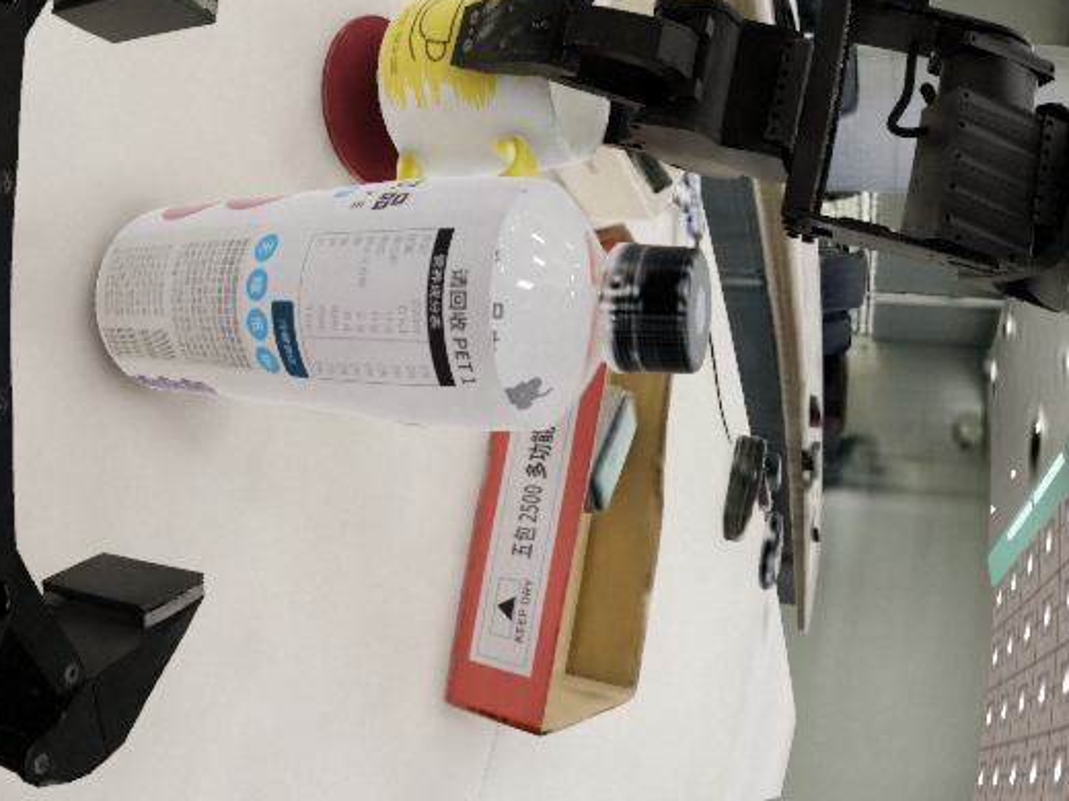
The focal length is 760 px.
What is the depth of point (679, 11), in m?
0.27
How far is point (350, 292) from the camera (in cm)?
17.6
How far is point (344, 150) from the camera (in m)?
0.34
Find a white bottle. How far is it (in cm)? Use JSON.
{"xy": [453, 313], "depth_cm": 16.5}
